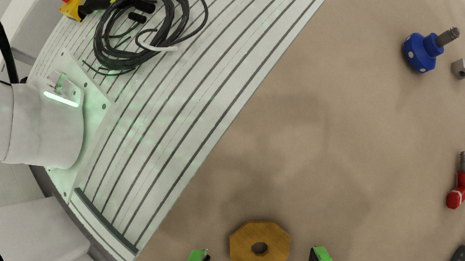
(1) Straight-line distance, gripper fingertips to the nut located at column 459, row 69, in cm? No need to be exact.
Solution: Roughly 28 cm.
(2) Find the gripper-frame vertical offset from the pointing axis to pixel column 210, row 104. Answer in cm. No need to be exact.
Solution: Up 12 cm.
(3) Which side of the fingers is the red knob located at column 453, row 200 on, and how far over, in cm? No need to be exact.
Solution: Right 21 cm.
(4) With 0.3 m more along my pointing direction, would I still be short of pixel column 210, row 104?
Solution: No.
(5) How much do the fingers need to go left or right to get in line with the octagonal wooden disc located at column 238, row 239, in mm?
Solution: Left 14 mm.
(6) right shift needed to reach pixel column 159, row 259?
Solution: No.
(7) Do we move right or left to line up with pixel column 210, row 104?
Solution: Left.
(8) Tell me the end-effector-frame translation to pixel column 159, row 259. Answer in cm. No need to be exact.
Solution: Left 8 cm / down 2 cm / forward 1 cm.
